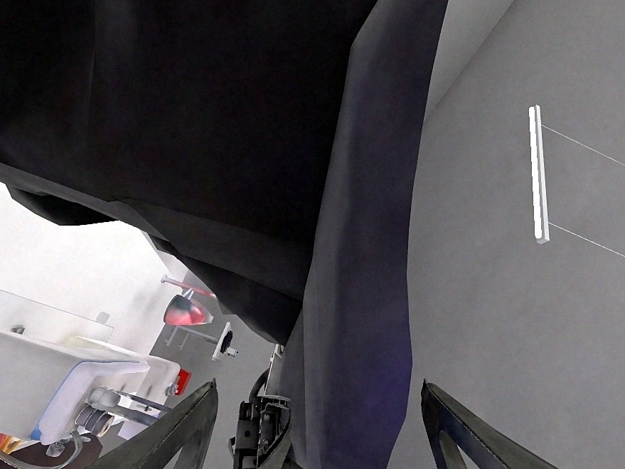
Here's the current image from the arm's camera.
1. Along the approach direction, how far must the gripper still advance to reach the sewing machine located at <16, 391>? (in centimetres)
12.0cm.
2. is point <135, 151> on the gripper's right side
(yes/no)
No.
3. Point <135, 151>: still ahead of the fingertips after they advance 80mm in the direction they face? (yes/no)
No.
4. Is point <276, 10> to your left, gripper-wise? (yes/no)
Yes.
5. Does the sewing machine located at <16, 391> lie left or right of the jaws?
Left.
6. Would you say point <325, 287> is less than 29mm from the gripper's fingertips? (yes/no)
No.
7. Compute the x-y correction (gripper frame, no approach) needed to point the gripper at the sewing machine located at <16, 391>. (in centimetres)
Left 30.3cm; down 12.2cm.
